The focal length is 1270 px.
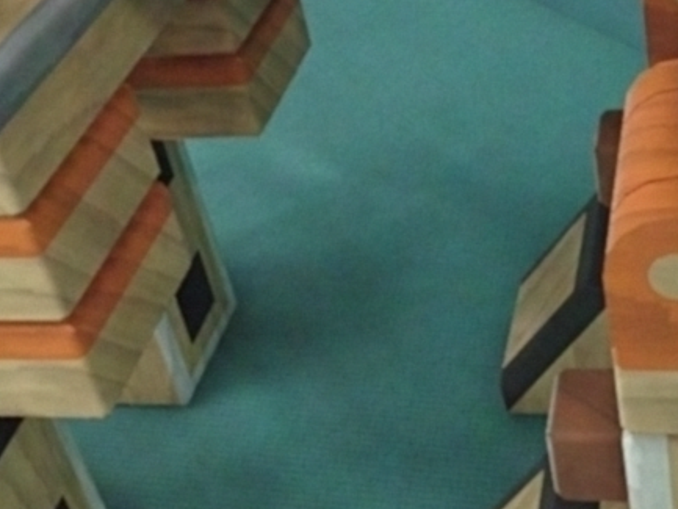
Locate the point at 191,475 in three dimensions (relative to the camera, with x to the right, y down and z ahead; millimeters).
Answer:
(-27, 41, 247)

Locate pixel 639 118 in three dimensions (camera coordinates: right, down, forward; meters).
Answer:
(0.034, -0.015, 0.142)

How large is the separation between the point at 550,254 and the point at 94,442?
0.318ft

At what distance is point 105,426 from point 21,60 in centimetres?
13.0

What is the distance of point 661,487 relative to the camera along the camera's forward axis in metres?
0.148

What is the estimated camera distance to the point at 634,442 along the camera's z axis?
0.477 feet

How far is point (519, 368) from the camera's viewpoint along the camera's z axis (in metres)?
0.232

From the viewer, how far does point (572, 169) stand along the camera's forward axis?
0.981ft

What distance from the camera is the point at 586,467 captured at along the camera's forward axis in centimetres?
16.3

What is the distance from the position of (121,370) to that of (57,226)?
0.024 metres

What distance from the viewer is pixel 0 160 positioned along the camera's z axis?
14.3cm

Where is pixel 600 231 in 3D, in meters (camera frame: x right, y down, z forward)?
(0.047, -0.004, 0.227)

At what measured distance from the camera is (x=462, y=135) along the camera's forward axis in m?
0.321

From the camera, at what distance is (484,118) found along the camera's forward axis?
0.325 metres

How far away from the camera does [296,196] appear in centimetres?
31.4
